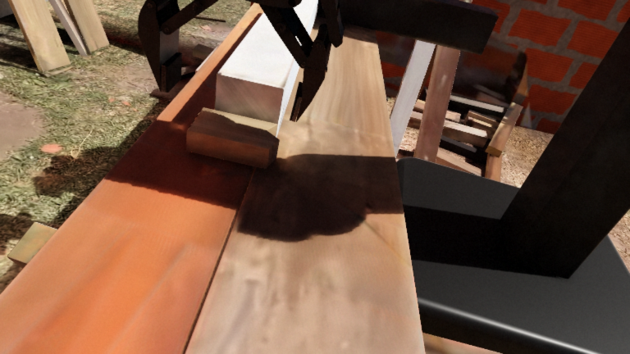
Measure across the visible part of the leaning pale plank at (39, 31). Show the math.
Real size: about 13.4 cm
Edges: (24, 38), (54, 25)
Apparent size = sqrt((54 - 24)^2 + (38 - 25)^2) = 33 px
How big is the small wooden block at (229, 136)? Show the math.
Real size: about 7.0 cm
Edges: (188, 127), (277, 148)
Apparent size = sqrt((277 - 188)^2 + (148 - 127)^2) = 91 px
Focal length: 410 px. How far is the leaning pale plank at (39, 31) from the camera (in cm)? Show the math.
Depth = focal length * real size / apparent size = 410 * 13.4 / 33 = 166.5 cm
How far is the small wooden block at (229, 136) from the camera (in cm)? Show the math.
Depth = focal length * real size / apparent size = 410 * 7.0 / 91 = 31.5 cm
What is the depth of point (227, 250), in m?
0.253
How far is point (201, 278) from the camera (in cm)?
23.2
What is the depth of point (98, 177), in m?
1.278
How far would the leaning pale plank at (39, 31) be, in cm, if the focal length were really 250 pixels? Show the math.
Depth = focal length * real size / apparent size = 250 * 13.4 / 33 = 101.5 cm
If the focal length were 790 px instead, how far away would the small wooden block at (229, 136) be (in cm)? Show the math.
Depth = focal length * real size / apparent size = 790 * 7.0 / 91 = 60.8 cm
